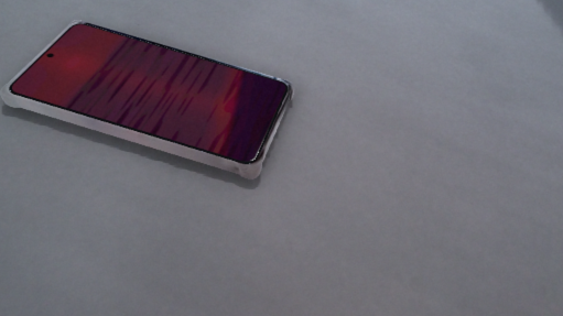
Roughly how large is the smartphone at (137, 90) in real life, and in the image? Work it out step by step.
Physical size ≈ 16.8 cm
Edge pixels: (33, 58), (275, 132)
Size in pixels = sqrt((275 - 33)^2 + (132 - 58)^2) = 253 px
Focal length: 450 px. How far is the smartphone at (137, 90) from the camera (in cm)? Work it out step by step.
Depth = focal length * physical size / size in pixels = 450 * 16.8 / 253 = 29.9 cm
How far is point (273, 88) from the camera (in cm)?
30.9
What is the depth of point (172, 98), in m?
0.291
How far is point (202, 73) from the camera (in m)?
0.308
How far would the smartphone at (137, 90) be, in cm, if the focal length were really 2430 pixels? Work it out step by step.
Depth = focal length * physical size / size in pixels = 2430 * 16.8 / 253 = 161.4 cm
